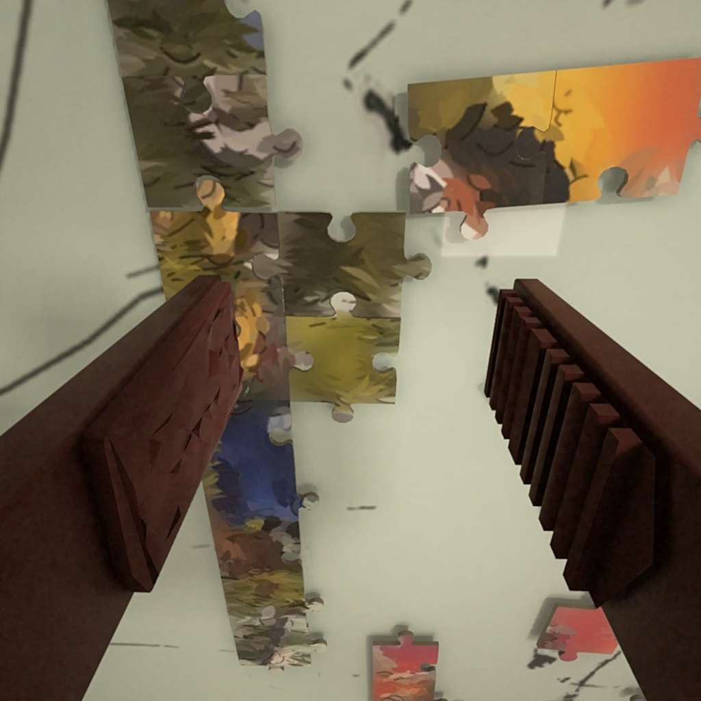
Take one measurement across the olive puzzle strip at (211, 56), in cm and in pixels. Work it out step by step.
True size ~ 3.2 cm
Opposite edges: (118, 56), (266, 56)
Size in the image = 266 - 118 = 148 px
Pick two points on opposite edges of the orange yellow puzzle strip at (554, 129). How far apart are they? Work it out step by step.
True size ~ 2.8 cm
Opposite edges: (549, 71), (561, 203)
Size in the image = sqrt((561 - 549)**2 + (203 - 71)**2) = 133 px
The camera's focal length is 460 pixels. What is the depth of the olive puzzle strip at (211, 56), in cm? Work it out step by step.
Depth = focal length * true size / size in the image = 460 * 3.2 / 148 = 9.9 cm
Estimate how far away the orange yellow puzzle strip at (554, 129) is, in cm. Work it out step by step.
Depth = focal length * true size / size in the image = 460 * 2.8 / 133 = 9.7 cm
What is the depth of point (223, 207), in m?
0.11
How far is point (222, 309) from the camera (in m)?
0.07
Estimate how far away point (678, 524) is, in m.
0.04
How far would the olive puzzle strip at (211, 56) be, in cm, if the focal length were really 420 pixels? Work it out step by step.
Depth = focal length * true size / size in the image = 420 * 3.2 / 148 = 9.1 cm
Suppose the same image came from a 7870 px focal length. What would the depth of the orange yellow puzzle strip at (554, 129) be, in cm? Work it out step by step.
Depth = focal length * true size / size in the image = 7870 * 2.8 / 133 = 165.7 cm
